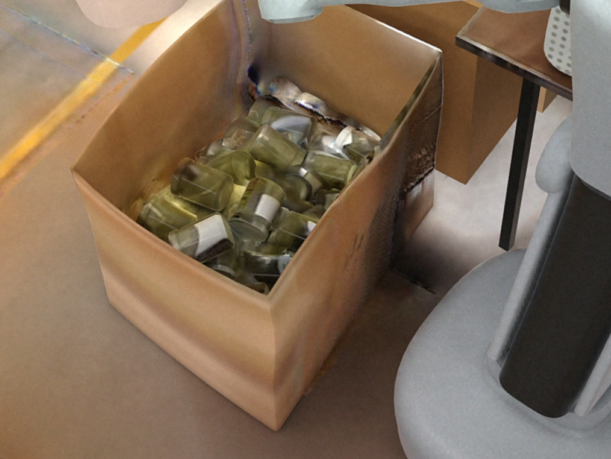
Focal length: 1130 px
The camera sees the spot at 500,77 at a depth of 2.54 meters.
The depth of the jar at 254,225 is 2.37 meters.
As the crow flies, the jar at 254,225 to the spot at 527,146 is 0.58 meters.
